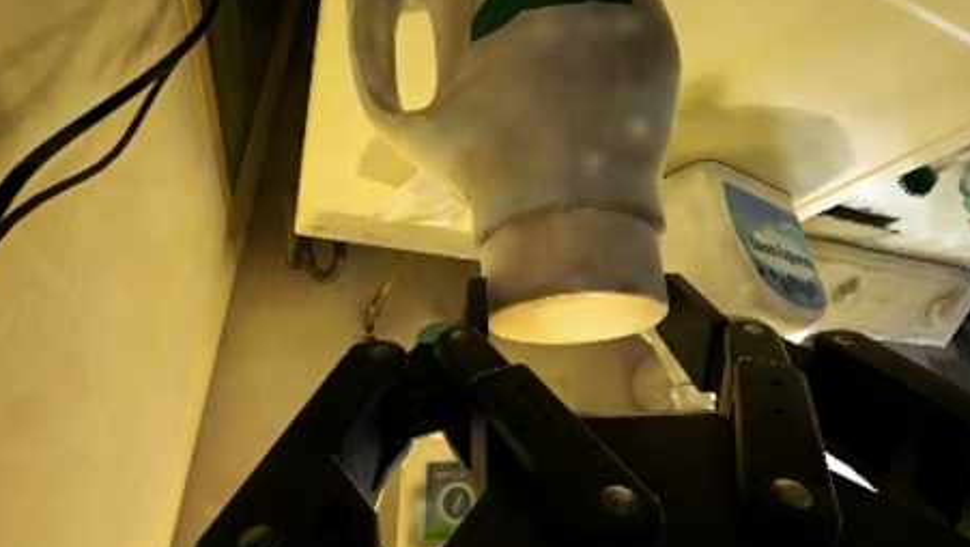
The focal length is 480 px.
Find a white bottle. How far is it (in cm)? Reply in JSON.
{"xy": [543, 57], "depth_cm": 15.8}
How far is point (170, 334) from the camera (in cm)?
52.6
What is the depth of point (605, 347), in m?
1.14
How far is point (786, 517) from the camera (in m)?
0.06
